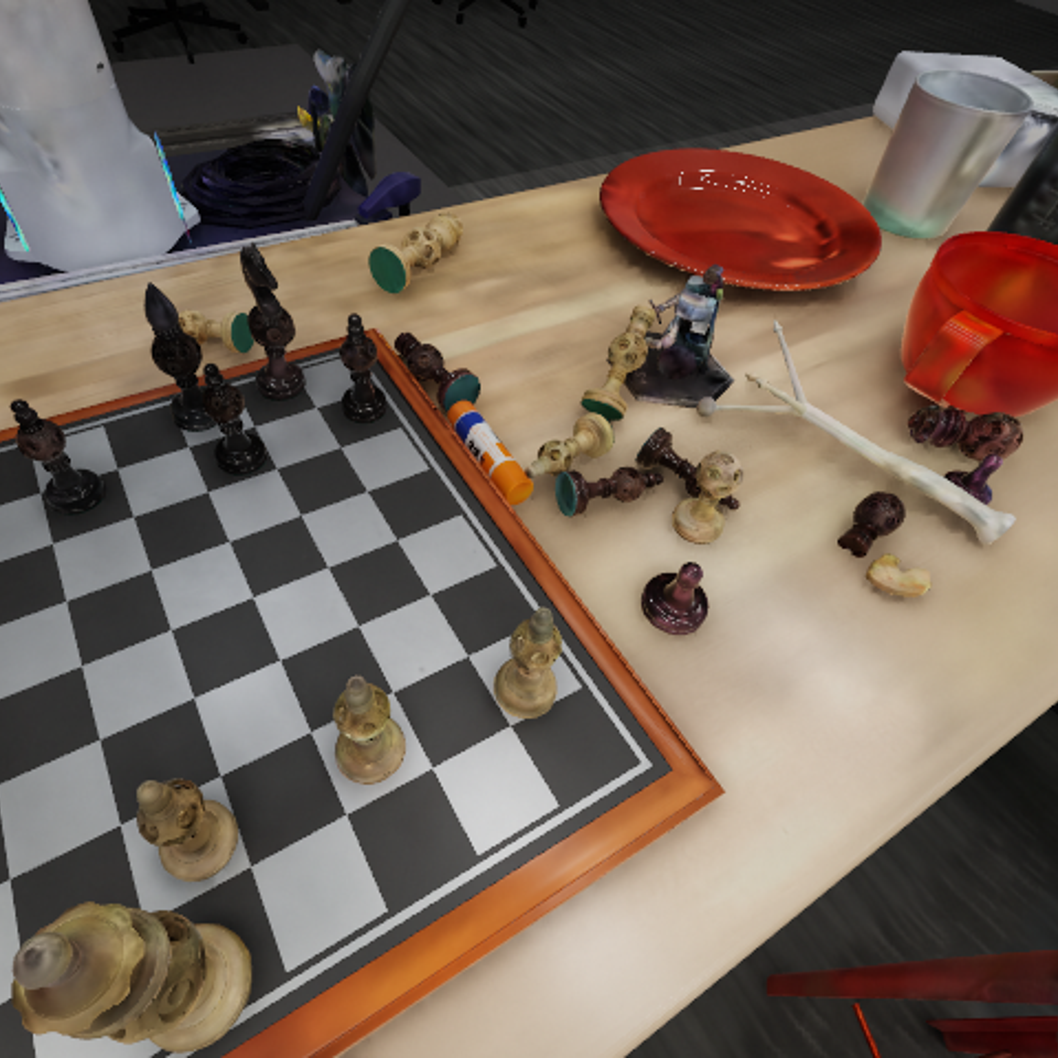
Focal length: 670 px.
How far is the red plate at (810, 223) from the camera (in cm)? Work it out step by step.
Physical size ~ 25.5 cm
Edge pixels: (602, 184), (879, 253)
Size in the image = sqrt((879 - 602)**2 + (253 - 184)**2) = 285 px
Depth = focal length * physical size / size in the image = 670 * 25.5 / 285 = 59.9 cm
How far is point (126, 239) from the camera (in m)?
0.650
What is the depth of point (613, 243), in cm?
61.1
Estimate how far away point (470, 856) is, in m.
0.267
